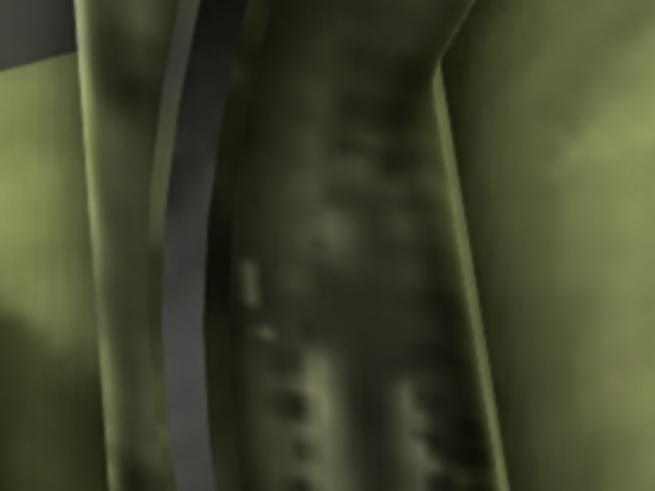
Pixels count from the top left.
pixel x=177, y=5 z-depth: 6.2 cm
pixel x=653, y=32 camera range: 7.0 cm
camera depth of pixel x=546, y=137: 7.3 cm
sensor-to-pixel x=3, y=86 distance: 7.5 cm
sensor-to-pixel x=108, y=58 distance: 6.4 cm
